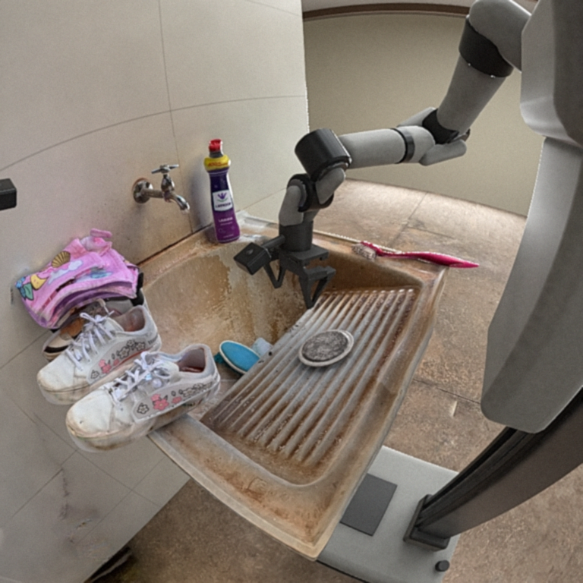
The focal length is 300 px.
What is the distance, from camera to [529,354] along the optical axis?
0.189 m

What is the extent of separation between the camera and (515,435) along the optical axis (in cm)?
32.5

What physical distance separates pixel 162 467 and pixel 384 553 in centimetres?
78.8

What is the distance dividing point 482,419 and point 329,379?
3.888 ft

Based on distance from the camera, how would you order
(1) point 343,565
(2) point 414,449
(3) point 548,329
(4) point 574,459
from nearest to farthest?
(3) point 548,329, (4) point 574,459, (1) point 343,565, (2) point 414,449

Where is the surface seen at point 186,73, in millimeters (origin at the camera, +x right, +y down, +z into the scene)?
(-239, -496, 515)

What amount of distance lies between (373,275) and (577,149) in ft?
1.683

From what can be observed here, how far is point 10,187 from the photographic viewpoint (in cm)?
19.3

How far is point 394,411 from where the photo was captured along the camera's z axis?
1.052 ft

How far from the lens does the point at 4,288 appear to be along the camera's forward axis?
350mm

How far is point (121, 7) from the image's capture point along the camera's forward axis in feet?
1.028

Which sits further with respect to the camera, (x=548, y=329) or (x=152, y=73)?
(x=152, y=73)

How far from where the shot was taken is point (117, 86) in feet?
1.324

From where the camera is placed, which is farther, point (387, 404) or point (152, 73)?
point (152, 73)

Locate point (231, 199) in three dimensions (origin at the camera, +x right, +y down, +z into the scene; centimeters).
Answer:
(-14.5, -22.2, 68.0)

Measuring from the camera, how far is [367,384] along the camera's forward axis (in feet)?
1.306

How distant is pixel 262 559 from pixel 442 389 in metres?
1.121
